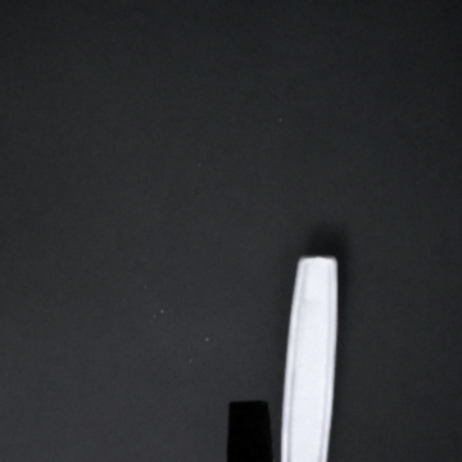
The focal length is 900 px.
which way in the cam pic up or down so the jaws face point (284, 89) -> That's a move up.
Depth to the white spoon, please. -> Roughly 0.230 meters from the viewpoint.
How far do I need to slide sideways to line up with the white spoon? -> Estimate: 0.006 meters left.
lateral offset of point (284, 89) from the gripper fingers? -> 0.014 meters left, approximately.
What forward advance puts the fingertips level with point (284, 89)? -> About 0.054 meters, forward only.
